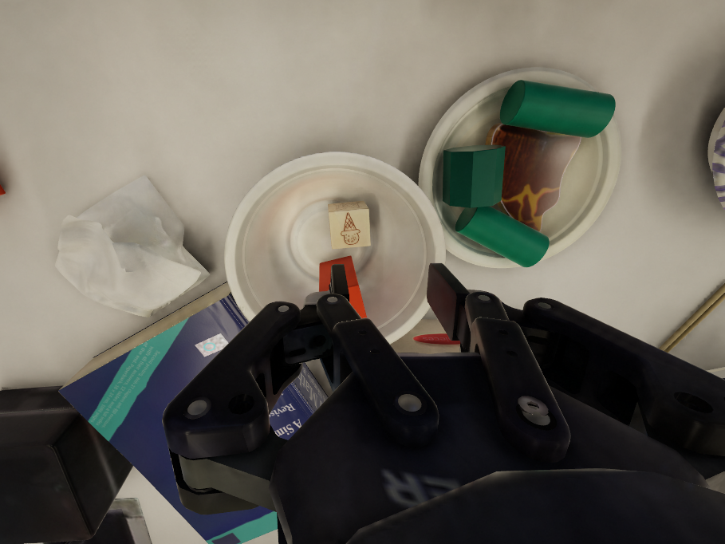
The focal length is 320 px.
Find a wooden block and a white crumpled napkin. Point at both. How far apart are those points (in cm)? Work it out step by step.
Wooden block: at (350, 227), depth ~ 24.1 cm
White crumpled napkin: at (143, 266), depth ~ 23.2 cm
Gap across the image ~ 15.3 cm
Depth gap = 24.1 - 23.2 = 0.9 cm
Total distance = sqrt(gap across the image**2 + depth gap**2) = sqrt(15.3**2 + 0.9**2) = 15.3 cm
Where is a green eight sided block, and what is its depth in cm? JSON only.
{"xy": [474, 166], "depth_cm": 22.2}
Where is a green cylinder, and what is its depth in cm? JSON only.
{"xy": [571, 105], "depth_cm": 21.1}
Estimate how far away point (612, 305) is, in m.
0.298
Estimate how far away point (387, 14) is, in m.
0.232
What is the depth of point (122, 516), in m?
0.390
